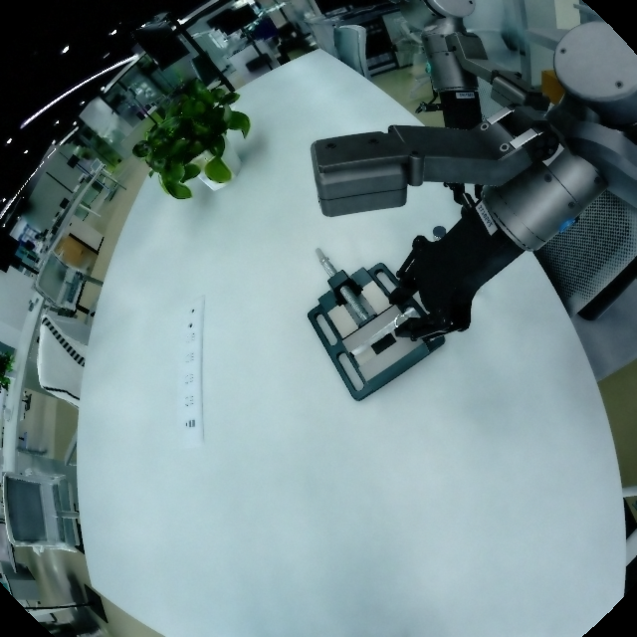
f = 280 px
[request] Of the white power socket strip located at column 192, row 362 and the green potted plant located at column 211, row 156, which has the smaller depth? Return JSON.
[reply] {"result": "white power socket strip"}
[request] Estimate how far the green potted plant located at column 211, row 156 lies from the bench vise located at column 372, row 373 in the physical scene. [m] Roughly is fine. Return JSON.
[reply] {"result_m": 0.68}
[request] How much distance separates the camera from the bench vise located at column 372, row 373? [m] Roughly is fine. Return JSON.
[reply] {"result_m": 0.31}
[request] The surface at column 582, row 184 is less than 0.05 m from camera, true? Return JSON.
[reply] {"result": false}
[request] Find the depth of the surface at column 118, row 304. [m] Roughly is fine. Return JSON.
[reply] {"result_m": 0.75}
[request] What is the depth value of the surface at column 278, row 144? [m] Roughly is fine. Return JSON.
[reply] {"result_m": 0.71}
